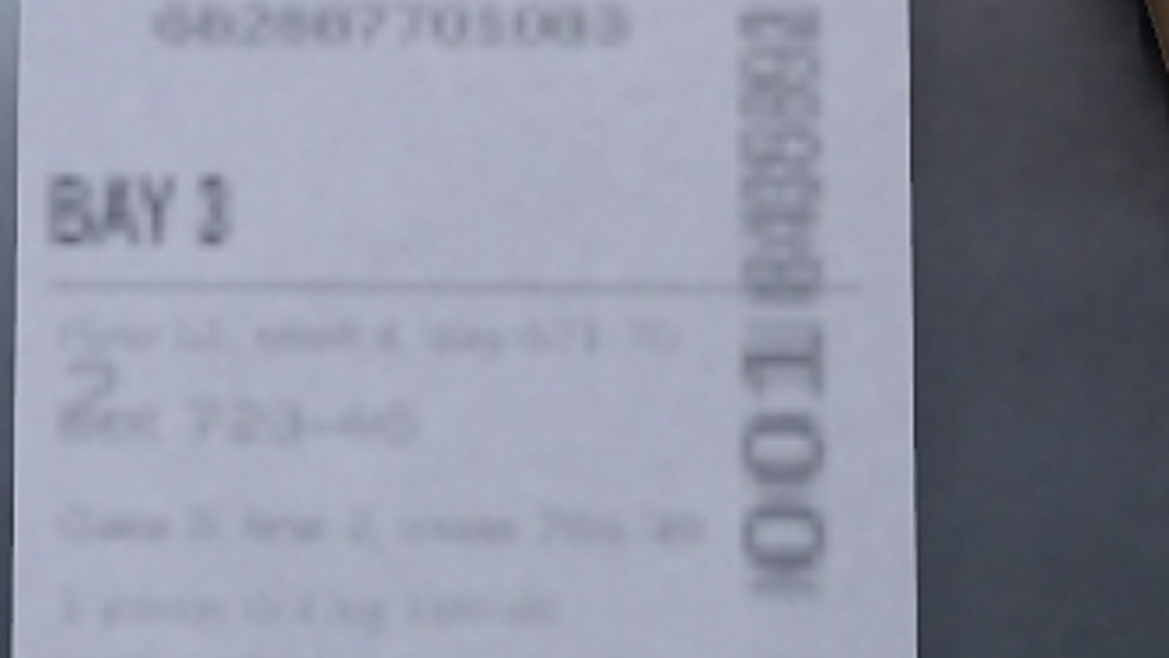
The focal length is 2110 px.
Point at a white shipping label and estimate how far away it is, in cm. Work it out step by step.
Position in the image: (435, 614)
Endpoints: (14, 402), (913, 402)
Apparent size = 913 - 14 = 899 px
Actual size ~ 7.6 cm
Depth = focal length * actual size / apparent size = 2110 * 7.6 / 899 = 17.8 cm
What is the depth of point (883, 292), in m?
0.18
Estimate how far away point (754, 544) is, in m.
0.18
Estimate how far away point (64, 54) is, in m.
0.18
